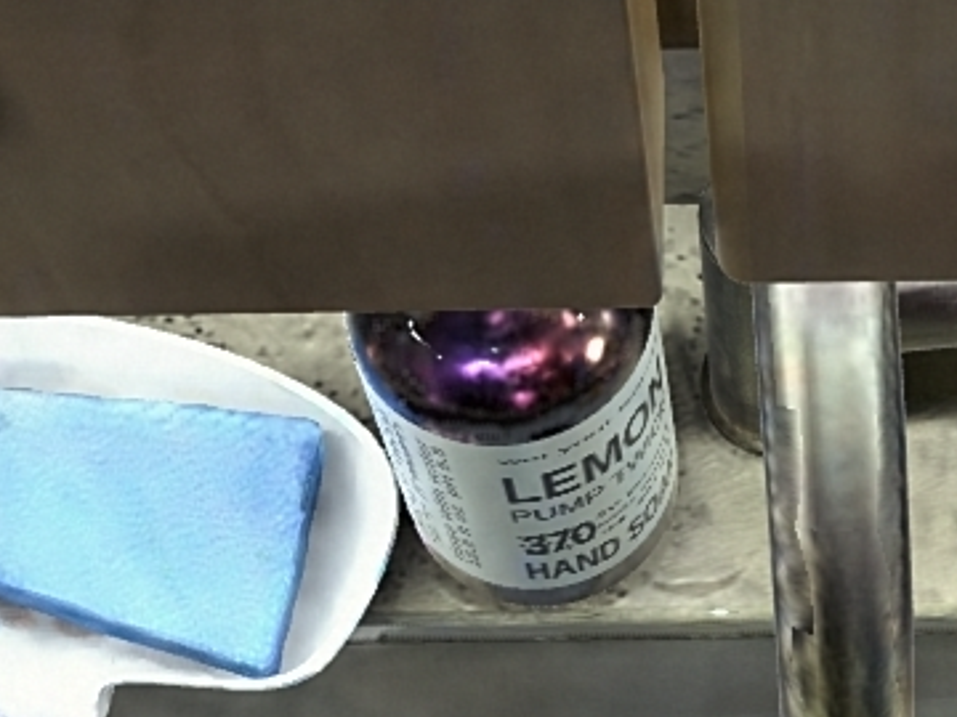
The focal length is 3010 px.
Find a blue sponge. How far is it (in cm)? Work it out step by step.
Position in the image: (33, 468)
Edge pixels: (74, 623), (129, 398)
Span in the image = √((129 - 74)² + (623 - 398)²) = 232 px
Actual span ≈ 6.3 cm
Distance from the camera = focal length · actual span / span in the image = 3010 · 6.3 / 232 = 81.7 cm
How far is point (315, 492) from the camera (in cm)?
80.8
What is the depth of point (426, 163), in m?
0.182
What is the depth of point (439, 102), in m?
0.174
